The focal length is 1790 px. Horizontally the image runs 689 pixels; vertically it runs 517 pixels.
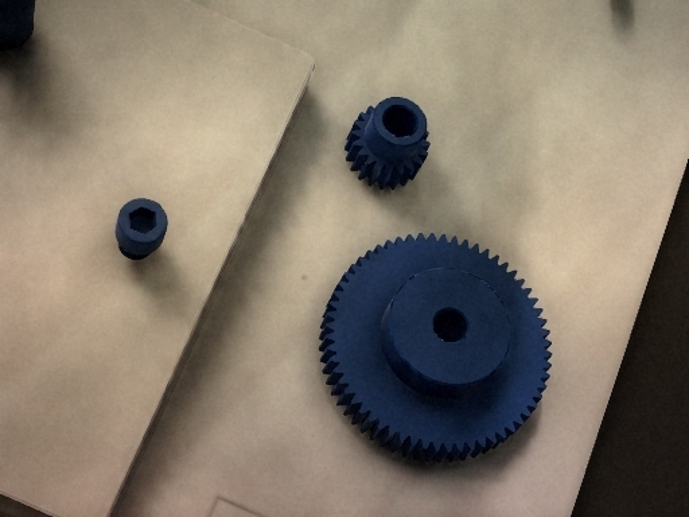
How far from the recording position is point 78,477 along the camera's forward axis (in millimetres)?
439

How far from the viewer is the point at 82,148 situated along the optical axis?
475 millimetres

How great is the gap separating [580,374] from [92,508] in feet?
0.47

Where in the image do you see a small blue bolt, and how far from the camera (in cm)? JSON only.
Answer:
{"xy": [137, 229], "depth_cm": 45.8}

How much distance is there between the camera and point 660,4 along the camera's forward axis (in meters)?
0.55

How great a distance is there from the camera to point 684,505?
1.617ft

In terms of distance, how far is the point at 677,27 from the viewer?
0.55 m

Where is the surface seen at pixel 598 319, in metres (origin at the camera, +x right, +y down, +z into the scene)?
(0.071, 0.017, 0.503)

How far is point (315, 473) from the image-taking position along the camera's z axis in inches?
18.39

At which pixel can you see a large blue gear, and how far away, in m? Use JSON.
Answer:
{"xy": [429, 380], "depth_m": 0.463}

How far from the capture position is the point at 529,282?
503mm

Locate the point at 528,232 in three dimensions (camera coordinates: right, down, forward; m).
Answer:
(0.052, -0.007, 0.509)

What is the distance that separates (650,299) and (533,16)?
0.305 feet

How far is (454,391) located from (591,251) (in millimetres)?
71

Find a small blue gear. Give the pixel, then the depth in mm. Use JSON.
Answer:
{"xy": [381, 146], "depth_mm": 491}

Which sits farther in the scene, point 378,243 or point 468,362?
point 378,243

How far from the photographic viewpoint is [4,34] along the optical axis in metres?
0.47

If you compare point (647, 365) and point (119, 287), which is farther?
point (647, 365)

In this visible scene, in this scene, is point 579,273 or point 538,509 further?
point 579,273

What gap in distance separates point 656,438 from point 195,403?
0.13 m
